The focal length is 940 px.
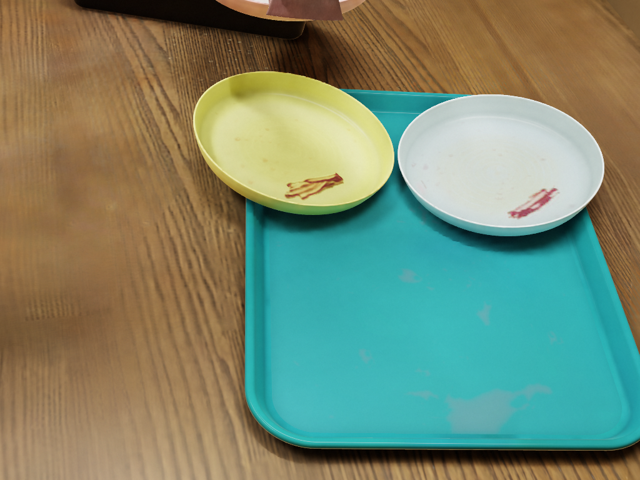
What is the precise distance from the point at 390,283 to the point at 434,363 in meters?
0.085

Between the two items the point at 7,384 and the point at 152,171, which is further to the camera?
the point at 152,171

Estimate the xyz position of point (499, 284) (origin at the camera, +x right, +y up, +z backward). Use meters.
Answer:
(0.148, -0.037, -0.778)

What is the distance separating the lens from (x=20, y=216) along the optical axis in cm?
78.8

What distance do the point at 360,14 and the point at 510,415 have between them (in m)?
0.546

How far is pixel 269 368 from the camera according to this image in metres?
0.696

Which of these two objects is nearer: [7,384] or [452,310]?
[7,384]

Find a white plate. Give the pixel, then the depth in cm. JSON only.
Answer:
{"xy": [560, 170], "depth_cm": 86.2}

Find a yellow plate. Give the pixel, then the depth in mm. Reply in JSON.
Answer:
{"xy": [255, 149], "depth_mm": 842}

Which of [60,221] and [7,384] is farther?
[60,221]

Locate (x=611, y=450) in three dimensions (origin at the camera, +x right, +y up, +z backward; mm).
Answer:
(210, -152, -676)

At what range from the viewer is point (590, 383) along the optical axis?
71.3cm

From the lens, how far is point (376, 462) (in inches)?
25.65

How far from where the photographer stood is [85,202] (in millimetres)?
807

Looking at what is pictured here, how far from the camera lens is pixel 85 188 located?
0.819 m

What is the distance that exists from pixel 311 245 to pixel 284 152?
4.14 inches

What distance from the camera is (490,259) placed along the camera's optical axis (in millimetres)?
798

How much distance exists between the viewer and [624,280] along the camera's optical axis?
31.49 inches

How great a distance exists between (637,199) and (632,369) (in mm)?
223
